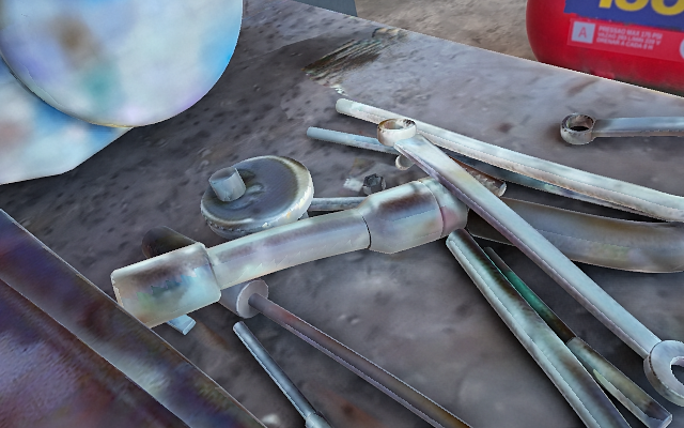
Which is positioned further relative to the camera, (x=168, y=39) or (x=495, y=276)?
(x=168, y=39)

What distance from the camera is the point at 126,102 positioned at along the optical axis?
315 millimetres

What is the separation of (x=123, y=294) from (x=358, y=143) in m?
0.164

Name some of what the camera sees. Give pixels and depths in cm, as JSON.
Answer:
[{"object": "ring wrench", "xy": [593, 125], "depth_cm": 29.4}, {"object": "combination wrench", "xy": [506, 219], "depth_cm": 23.8}, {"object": "long metal rod", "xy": [245, 301], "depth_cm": 24.9}, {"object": "round metal disc", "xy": [275, 181], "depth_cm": 26.7}, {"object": "large socket wrench", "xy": [166, 286], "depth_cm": 22.3}]

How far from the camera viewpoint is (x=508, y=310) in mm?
227

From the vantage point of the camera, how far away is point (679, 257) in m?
0.222

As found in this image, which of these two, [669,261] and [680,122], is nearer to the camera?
[669,261]

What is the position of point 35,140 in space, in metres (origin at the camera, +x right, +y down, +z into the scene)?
(-0.174, -0.041, 0.316)

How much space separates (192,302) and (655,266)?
18.9 cm

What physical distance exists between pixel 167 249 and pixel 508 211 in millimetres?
165

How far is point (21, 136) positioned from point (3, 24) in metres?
0.069

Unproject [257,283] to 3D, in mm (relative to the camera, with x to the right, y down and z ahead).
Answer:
(-38, 31, 252)

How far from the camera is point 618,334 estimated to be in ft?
0.688

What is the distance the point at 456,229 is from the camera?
25.9 cm

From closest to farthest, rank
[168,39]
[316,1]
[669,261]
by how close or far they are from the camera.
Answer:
[669,261] < [168,39] < [316,1]

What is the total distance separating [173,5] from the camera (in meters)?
0.307

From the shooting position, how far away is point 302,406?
0.722 ft

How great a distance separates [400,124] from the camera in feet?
0.926
